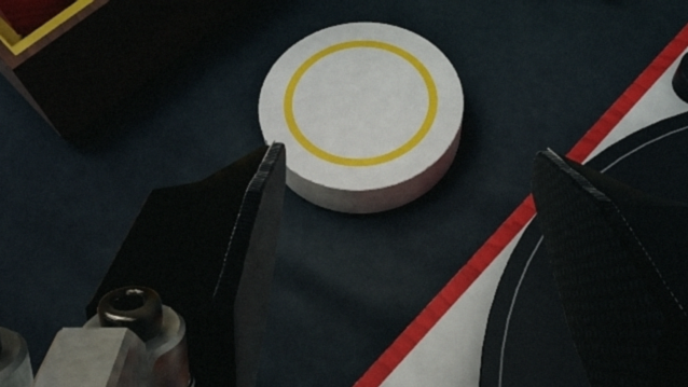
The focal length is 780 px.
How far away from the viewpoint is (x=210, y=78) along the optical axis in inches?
12.06

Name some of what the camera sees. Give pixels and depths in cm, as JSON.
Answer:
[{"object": "white disc", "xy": [335, 97], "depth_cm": 27.6}]

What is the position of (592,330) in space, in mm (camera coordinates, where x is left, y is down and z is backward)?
(-31, 17, -97)

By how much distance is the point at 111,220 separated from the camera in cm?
28.5

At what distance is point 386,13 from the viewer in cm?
31.7

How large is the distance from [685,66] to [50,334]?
0.739 ft

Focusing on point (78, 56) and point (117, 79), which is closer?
point (78, 56)

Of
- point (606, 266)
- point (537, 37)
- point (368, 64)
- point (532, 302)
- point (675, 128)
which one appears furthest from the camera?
point (537, 37)

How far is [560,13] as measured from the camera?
0.312m

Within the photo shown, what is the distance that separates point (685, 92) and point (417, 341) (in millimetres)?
110

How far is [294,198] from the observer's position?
0.280 m

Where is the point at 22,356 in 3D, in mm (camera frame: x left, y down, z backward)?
(27, 14, -65)

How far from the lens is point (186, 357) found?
70mm

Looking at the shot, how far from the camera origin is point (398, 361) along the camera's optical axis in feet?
0.665

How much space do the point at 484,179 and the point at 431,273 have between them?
1.59 inches

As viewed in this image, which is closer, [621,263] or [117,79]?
[621,263]

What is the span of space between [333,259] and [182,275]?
18.8cm

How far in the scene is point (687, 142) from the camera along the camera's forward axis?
0.209m
